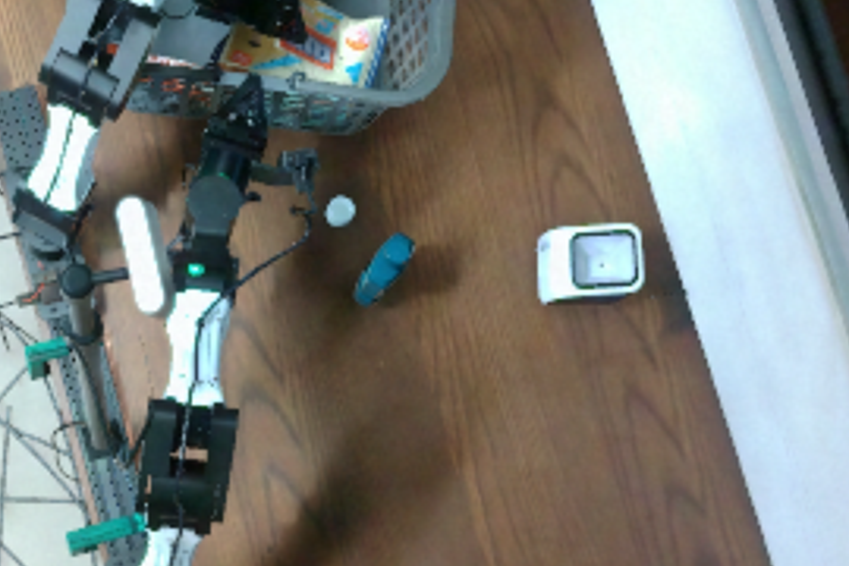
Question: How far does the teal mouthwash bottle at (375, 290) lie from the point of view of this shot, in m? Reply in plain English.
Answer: Its depth is about 2.08 metres.

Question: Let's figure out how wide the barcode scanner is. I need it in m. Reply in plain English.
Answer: I'd put it at 0.13 metres.

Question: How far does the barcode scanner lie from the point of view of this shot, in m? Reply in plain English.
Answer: 2.16 metres from the camera.

